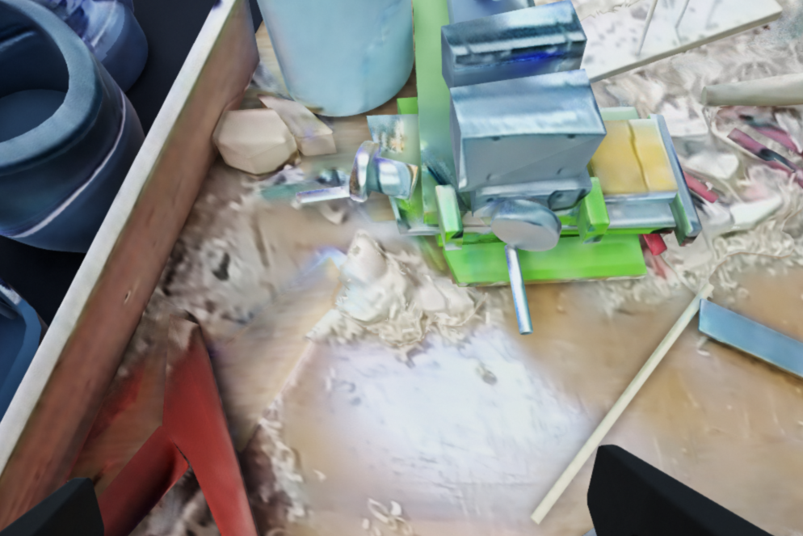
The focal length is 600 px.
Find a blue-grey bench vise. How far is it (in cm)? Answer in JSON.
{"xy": [551, 204], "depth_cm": 36.9}
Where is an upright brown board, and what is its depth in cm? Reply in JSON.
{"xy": [70, 343], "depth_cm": 32.4}
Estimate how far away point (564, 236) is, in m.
0.423
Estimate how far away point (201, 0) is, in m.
0.575
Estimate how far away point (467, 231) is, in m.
0.411
